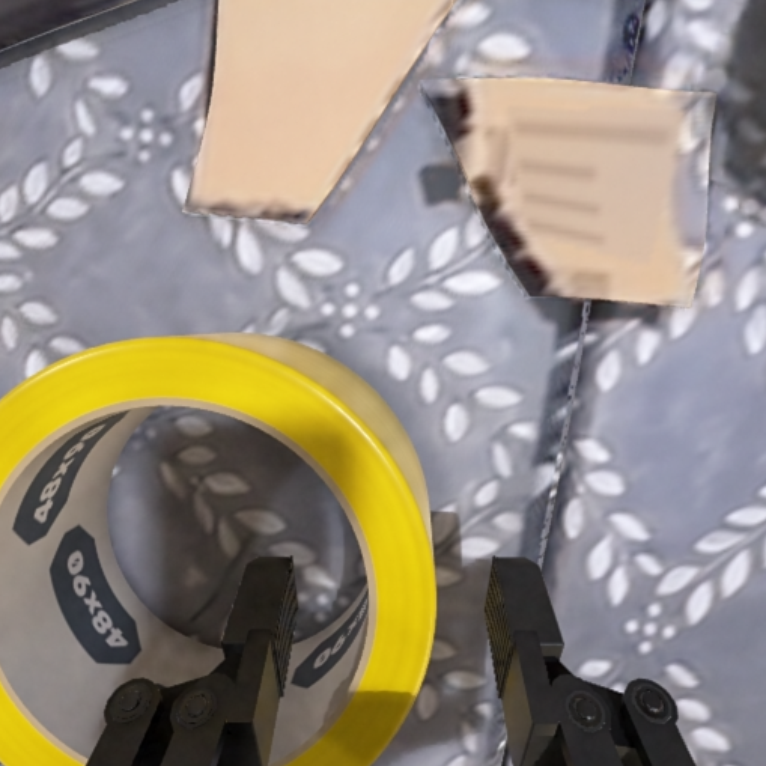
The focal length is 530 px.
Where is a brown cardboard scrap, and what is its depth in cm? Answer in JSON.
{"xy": [587, 212], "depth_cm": 13.9}
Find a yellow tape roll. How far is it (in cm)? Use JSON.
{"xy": [32, 500], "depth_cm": 11.8}
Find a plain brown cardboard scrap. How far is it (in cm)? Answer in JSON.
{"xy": [328, 42], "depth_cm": 13.7}
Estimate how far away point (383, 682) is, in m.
0.107
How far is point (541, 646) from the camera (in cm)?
8.6
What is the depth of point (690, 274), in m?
0.140
